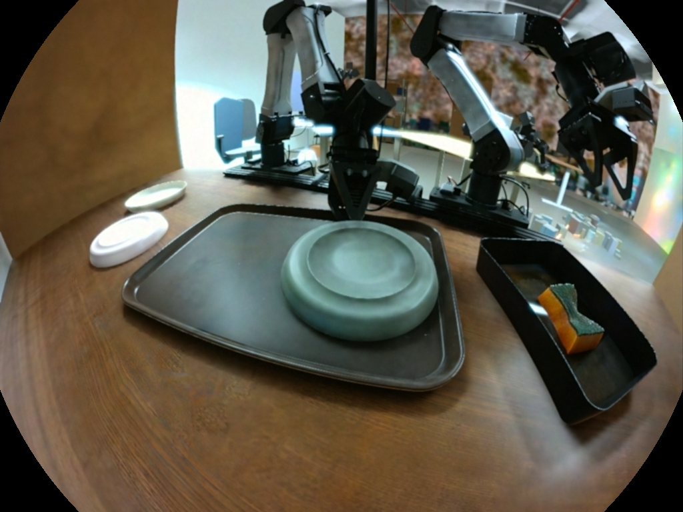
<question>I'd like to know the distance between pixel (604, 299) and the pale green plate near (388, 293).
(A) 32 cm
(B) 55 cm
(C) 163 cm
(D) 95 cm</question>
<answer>A</answer>
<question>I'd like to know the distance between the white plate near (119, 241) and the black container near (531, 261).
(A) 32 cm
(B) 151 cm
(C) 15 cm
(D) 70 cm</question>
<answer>D</answer>
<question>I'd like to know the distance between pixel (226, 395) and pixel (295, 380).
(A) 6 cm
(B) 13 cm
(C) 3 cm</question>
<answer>A</answer>
